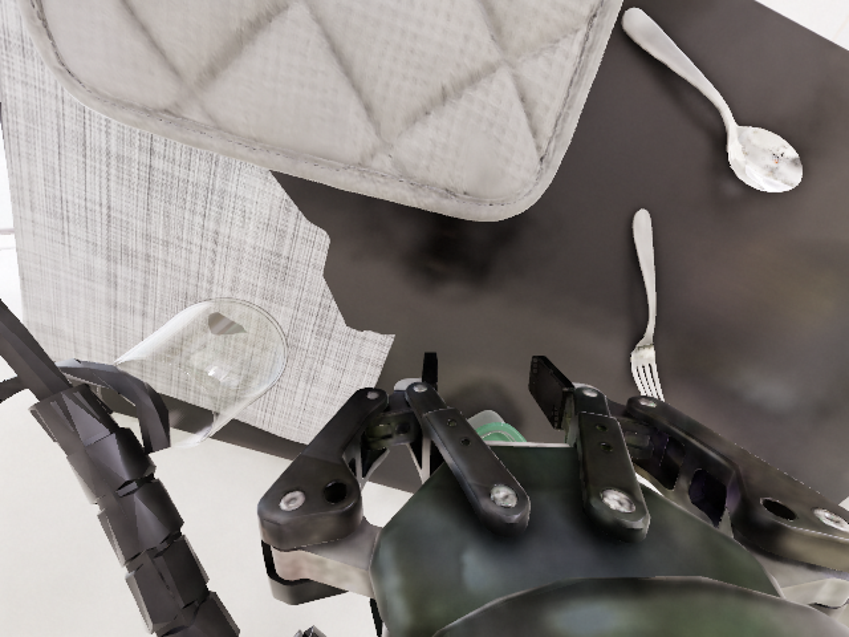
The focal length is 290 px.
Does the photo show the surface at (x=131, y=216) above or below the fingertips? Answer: above
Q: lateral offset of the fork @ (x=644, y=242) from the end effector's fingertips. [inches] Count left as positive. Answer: -5.7
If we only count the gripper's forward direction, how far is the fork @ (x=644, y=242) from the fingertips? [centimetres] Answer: 9.8
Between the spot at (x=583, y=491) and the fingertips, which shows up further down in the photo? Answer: the spot at (x=583, y=491)
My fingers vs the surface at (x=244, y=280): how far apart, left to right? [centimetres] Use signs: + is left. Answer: 19.6
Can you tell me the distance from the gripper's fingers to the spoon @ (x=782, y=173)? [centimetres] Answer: 27.2
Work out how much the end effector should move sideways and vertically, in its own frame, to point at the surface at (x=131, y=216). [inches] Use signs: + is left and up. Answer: (10.9, 3.4)
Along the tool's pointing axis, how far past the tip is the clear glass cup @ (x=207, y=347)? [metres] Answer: 0.018
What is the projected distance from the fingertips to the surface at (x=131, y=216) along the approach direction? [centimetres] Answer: 9.7
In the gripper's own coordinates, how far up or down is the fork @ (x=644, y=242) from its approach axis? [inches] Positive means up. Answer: 2.6
